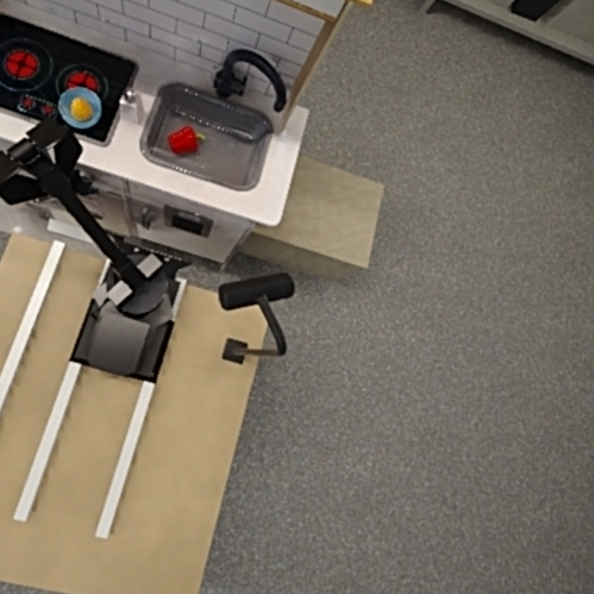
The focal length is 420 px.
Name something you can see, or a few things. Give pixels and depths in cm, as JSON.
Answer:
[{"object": "blue bowl", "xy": [66, 101], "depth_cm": 75.0}]

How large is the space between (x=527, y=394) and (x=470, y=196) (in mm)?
783

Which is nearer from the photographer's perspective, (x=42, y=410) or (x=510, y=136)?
(x=42, y=410)

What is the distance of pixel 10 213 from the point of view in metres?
1.20

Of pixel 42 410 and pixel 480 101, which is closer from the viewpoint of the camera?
pixel 42 410

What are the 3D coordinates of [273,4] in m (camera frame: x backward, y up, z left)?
(-0.676, 0.500, 0.042)

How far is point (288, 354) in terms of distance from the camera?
56.54 inches

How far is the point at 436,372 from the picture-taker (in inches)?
63.14

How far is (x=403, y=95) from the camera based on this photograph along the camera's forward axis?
67.43 inches

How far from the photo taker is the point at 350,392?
1490 millimetres

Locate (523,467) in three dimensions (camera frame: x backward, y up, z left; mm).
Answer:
(-1666, -598, -793)

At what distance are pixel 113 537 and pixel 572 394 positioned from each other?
171.2 cm

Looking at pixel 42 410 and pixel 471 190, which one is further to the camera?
pixel 471 190

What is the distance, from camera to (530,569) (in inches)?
63.89

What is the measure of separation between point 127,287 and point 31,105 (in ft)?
1.50

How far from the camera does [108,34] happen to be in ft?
2.65

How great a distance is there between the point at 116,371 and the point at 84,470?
195mm

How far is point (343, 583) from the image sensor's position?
140.9 cm
